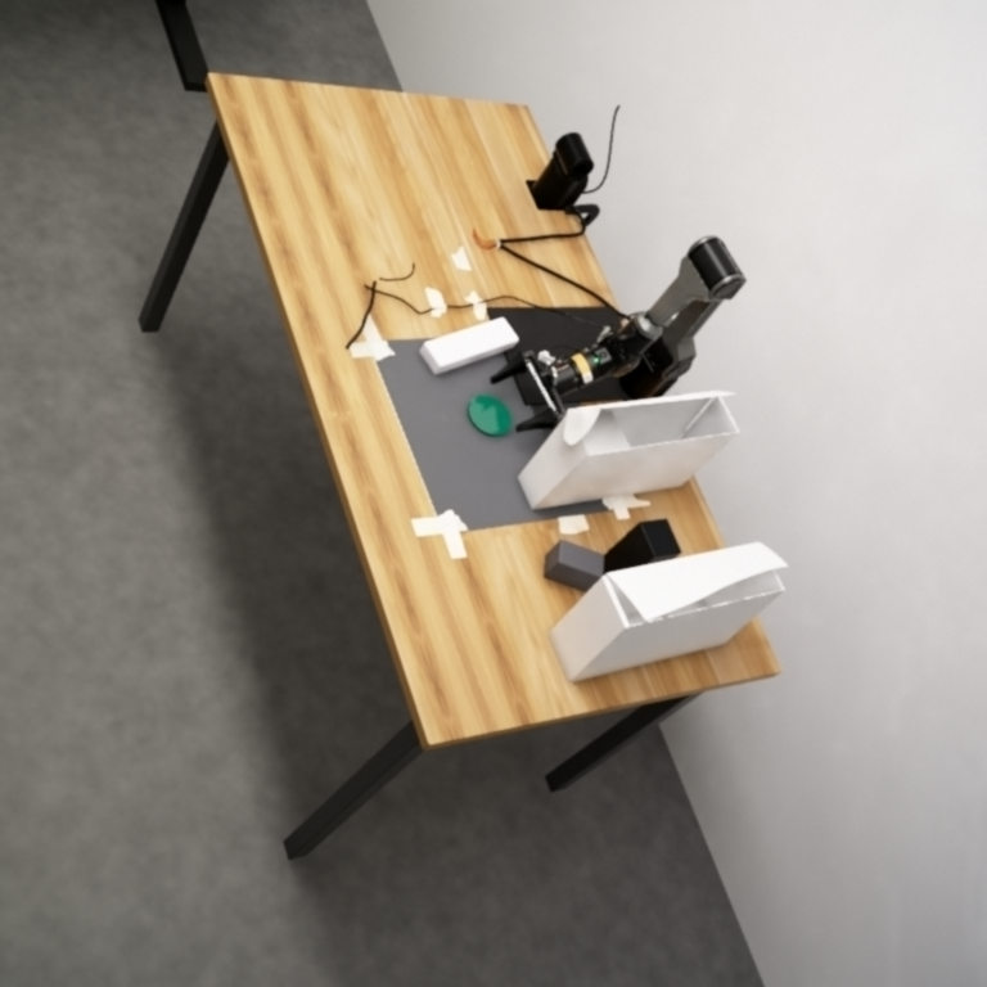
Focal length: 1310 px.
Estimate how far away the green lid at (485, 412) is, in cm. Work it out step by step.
True size ≈ 8.5 cm
Edges: (472, 399), (506, 433)
Size in pixels = √((506 - 472)² + (433 - 399)²) = 48 px
Depth = focal length · true size / size in pixels = 1310 · 8.5 / 48 = 232.0 cm
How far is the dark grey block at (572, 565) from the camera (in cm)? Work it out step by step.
True size ≈ 7.4 cm
Edges: (566, 585), (580, 546)
Size in pixels = √((580 - 566)² + (585 - 546)²) = 41 px
Depth = focal length · true size / size in pixels = 1310 · 7.4 / 41 = 236.4 cm
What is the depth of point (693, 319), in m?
2.365
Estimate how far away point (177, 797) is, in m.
2.520
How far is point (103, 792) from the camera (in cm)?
246.2
